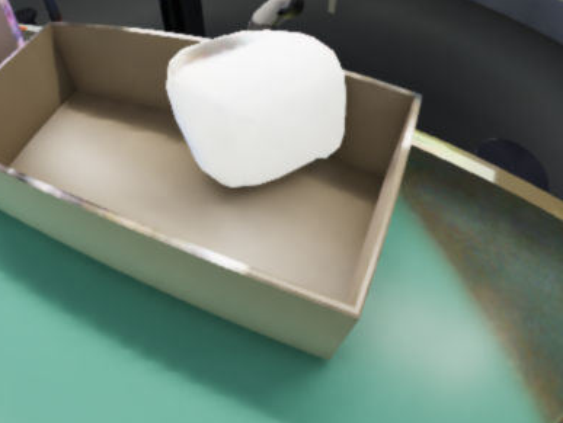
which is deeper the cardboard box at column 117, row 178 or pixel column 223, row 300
cardboard box at column 117, row 178

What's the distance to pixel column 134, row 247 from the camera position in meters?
0.170

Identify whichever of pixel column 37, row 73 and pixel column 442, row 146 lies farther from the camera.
pixel column 442, row 146

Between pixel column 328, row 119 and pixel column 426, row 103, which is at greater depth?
pixel column 426, row 103

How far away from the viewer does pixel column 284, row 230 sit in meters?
0.236

